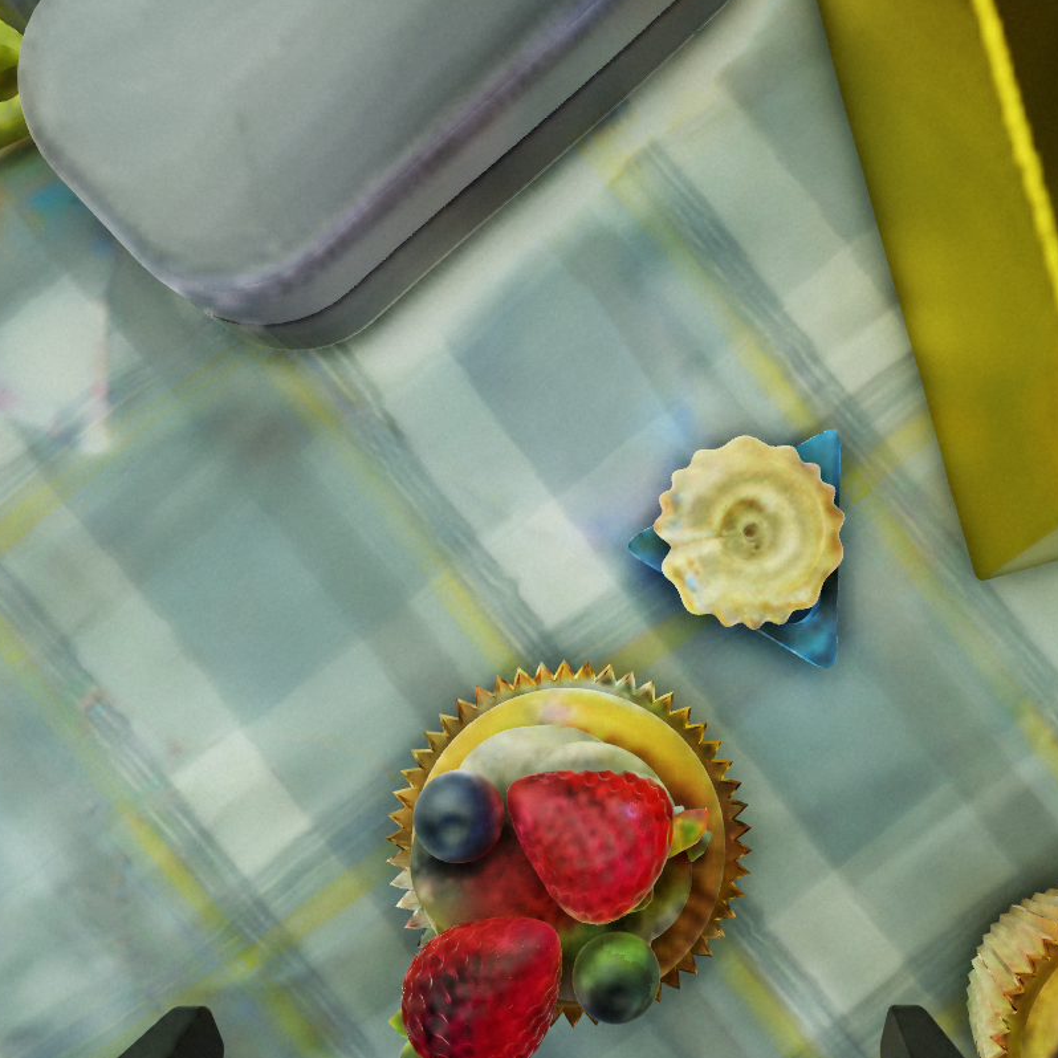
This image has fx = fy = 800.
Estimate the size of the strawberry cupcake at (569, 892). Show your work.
Physical size ~ 6.9 cm
Endpoints: (566, 663), (572, 1026)
Size in pixels = sqrt((572 - 566)**2 + (1026 - 663)**2) = 363 px
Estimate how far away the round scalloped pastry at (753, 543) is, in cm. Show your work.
Physical size ~ 4.0 cm
Endpoints: (733, 439), (768, 621)
Size in pixels = sqrt((768 - 733)**2 + (621 - 439)**2) = 185 px
Depth = focal length * physical size / size in pixels = 800 * 4.0 / 185 = 17.3 cm
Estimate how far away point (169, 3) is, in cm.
14.8
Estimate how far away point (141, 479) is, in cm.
18.5
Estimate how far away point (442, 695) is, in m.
0.184
